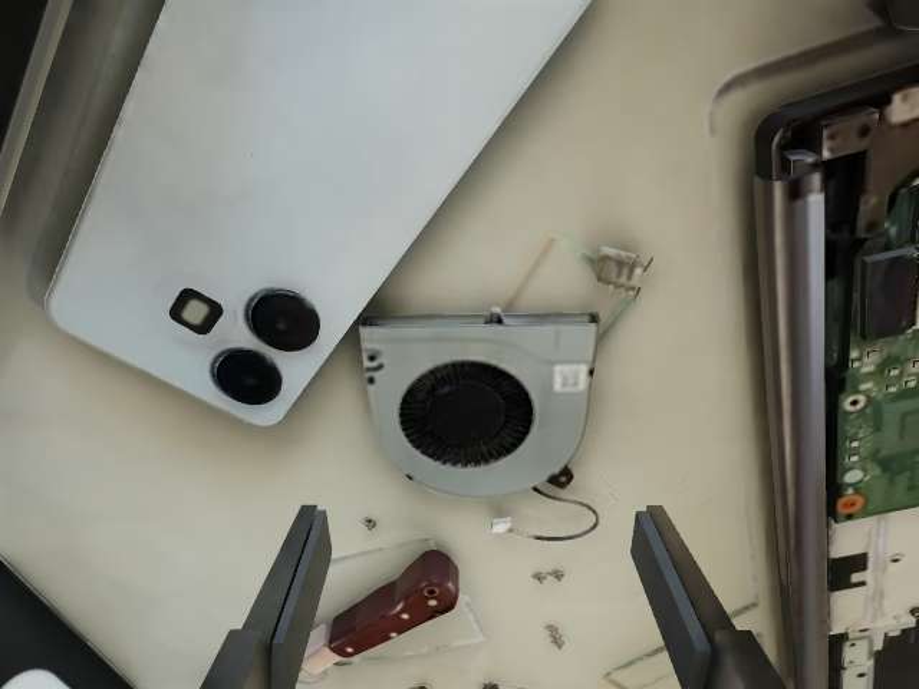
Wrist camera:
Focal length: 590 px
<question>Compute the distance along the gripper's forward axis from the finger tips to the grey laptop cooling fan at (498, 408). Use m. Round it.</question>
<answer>0.04 m</answer>
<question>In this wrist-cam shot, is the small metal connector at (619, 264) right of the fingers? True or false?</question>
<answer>true</answer>
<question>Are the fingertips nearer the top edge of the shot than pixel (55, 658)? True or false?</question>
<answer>true</answer>
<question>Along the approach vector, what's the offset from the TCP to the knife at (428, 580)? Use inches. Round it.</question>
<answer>2 in</answer>
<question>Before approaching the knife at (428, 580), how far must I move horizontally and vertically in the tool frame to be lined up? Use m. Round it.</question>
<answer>0.02 m left and 0.06 m down</answer>
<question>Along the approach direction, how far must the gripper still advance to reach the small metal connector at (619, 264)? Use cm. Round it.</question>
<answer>3 cm</answer>
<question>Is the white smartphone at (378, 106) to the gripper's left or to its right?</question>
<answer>left</answer>
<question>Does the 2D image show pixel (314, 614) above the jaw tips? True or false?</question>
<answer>false</answer>
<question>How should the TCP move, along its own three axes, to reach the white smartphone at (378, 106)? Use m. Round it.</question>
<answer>0.02 m left, 0.10 m up and 0.03 m forward</answer>
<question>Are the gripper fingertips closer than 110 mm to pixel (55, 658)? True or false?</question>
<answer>false</answer>
